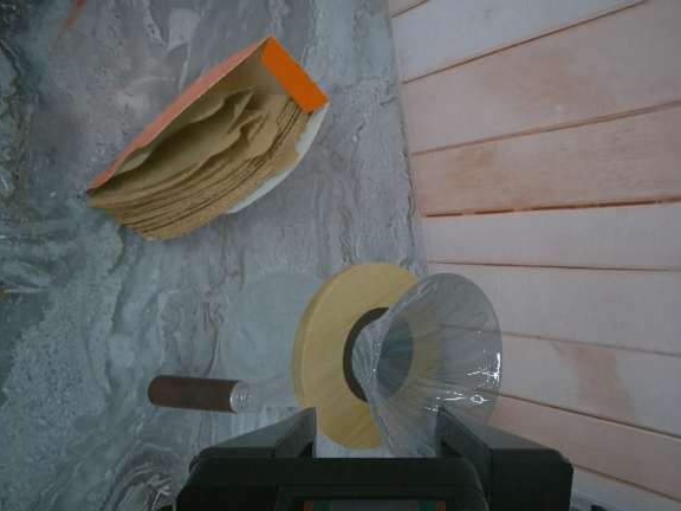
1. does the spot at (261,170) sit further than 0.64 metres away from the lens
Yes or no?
No
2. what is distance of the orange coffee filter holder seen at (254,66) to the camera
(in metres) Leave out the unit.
0.31
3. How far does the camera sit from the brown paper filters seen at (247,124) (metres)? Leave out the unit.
0.30
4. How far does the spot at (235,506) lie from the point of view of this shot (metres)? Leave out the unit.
0.11
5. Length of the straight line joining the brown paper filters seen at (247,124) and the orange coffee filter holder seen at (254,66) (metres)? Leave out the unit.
0.04
